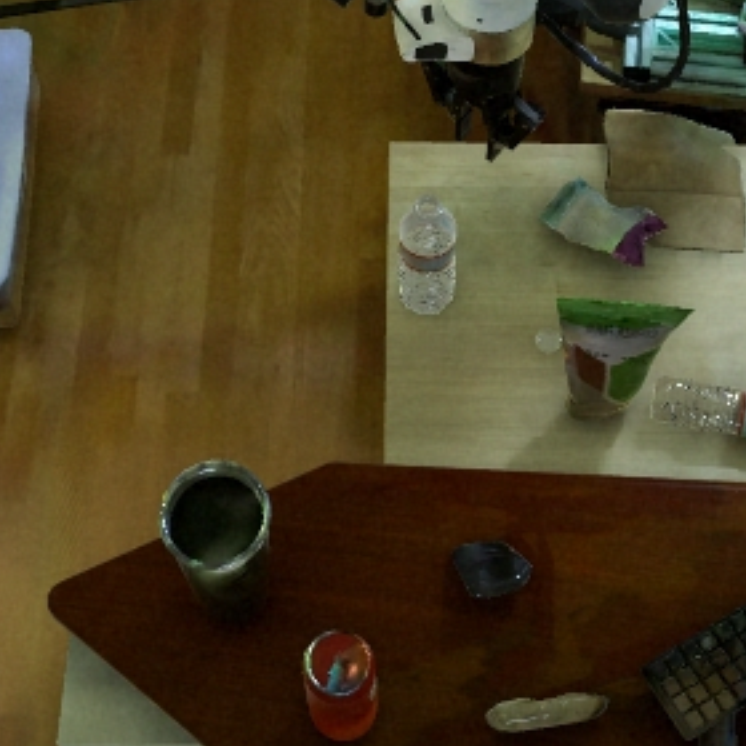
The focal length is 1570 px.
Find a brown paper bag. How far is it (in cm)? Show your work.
Location: (646, 169)
Endpoints: (608, 181), (742, 181)
Size in pixels = 742 - 608 = 134 px
Actual size ≈ 16.9 cm
Distance = focal length * actual size / size in pixels = 1570 * 16.9 / 134 = 198.0 cm
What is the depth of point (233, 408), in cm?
278.4
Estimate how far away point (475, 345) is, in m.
1.844
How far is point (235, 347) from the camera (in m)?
2.848
